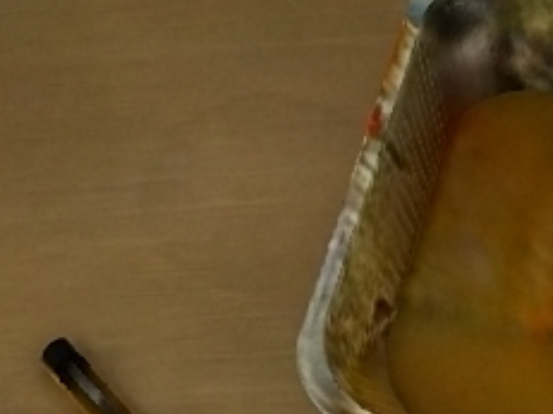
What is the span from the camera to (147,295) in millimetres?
579

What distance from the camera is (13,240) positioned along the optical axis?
603 mm

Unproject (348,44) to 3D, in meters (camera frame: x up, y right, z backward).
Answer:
(0.092, 0.040, -0.667)

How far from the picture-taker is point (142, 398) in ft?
1.790

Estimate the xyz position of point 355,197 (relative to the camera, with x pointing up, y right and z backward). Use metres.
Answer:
(0.004, 0.036, -0.529)

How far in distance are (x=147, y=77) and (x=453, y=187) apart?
18.8cm

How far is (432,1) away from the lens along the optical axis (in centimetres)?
59.5

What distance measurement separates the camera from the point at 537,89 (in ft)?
2.075

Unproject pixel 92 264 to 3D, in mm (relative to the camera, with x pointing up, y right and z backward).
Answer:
(-30, -95, -592)

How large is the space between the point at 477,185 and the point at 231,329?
0.484 ft

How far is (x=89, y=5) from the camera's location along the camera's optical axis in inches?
27.49

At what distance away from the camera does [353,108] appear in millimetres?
640

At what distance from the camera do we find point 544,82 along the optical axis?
0.629 m

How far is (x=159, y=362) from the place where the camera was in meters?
0.556
